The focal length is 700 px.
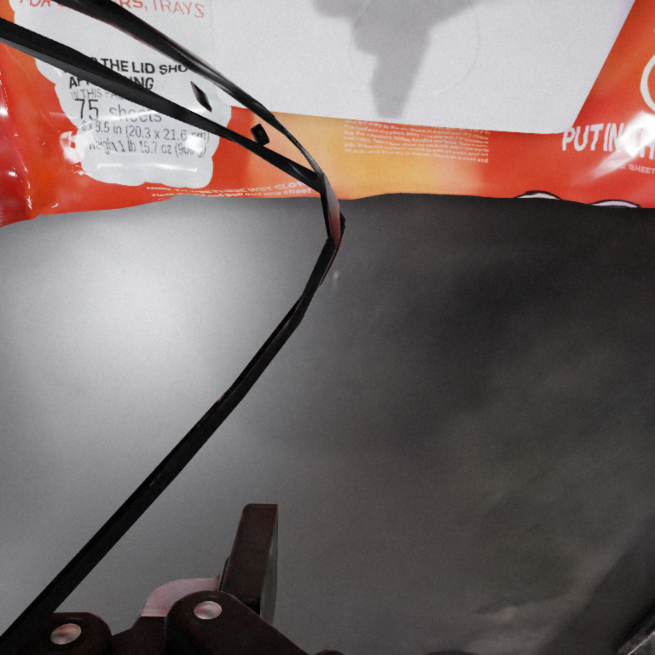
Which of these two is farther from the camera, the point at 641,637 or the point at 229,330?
the point at 641,637

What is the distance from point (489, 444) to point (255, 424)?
4.46 inches

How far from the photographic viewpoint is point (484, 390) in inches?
12.71

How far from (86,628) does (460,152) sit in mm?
190

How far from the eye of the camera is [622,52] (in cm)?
20.8

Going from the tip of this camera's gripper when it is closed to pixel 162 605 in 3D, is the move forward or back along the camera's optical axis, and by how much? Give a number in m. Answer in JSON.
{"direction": "back", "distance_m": 0.049}

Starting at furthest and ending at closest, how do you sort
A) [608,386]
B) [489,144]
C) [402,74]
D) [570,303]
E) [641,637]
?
[641,637], [608,386], [570,303], [489,144], [402,74]

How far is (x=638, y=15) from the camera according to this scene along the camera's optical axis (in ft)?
0.648

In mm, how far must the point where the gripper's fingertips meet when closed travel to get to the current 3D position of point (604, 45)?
136

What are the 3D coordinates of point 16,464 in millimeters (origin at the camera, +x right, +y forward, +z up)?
(-150, 340, -66)

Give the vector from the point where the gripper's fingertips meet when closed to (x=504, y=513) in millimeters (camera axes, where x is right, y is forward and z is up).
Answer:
(59, 203, -52)

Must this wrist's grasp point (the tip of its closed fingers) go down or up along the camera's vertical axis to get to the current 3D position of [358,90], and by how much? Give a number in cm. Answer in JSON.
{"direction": "up", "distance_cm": 11.6}

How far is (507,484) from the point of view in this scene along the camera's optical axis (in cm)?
35.3

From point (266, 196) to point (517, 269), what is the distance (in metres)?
0.112

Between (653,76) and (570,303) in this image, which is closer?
(653,76)

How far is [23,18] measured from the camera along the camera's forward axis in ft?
0.649

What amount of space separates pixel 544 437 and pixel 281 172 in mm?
188

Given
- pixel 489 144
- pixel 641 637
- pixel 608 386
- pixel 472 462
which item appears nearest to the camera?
pixel 489 144

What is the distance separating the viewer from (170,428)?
33.0cm

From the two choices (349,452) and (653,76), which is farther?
(349,452)

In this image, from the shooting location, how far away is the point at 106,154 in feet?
0.750

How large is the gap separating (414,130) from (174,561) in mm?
264

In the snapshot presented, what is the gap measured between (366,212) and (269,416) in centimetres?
10.9

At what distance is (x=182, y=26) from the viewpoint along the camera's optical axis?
20.2cm

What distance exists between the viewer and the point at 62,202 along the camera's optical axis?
247 mm

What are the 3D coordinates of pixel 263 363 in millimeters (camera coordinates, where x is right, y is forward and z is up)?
(-11, 119, -6)

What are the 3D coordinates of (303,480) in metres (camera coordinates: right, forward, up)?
(-0.012, 0.349, -0.076)
